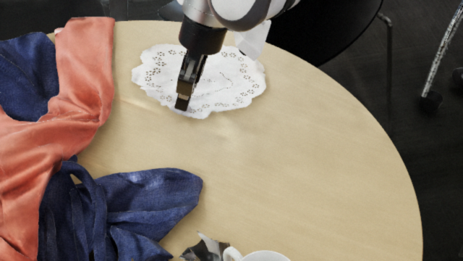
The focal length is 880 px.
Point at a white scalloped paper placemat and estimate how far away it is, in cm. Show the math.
Pixel: (211, 67)
Opposite edges: (131, 79), (265, 83)
Size in the image = sqrt((265 - 131)^2 + (83 - 79)^2) = 134 px
Physical size ≈ 24.3 cm
Depth = focal length * physical size / size in the image = 880 * 24.3 / 134 = 159.6 cm
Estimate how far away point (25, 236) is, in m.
1.27
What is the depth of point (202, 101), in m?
1.54
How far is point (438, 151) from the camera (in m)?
2.48
